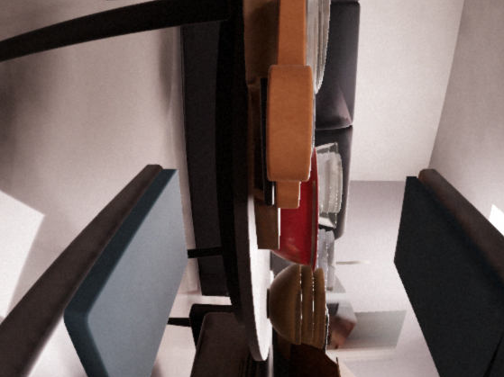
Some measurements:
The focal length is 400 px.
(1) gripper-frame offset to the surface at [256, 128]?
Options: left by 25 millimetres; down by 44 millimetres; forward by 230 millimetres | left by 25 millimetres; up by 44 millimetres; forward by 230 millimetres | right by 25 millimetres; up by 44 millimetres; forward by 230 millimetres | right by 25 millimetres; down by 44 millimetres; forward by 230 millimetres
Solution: left by 25 millimetres; down by 44 millimetres; forward by 230 millimetres
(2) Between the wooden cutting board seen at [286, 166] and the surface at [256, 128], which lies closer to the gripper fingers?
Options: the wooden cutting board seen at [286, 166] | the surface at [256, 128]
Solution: the wooden cutting board seen at [286, 166]
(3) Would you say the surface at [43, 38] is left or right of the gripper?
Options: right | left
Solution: left
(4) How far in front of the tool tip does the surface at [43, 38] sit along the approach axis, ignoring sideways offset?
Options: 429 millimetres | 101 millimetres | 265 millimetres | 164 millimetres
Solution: 265 millimetres
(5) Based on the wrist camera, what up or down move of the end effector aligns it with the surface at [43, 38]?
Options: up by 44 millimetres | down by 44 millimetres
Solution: up by 44 millimetres
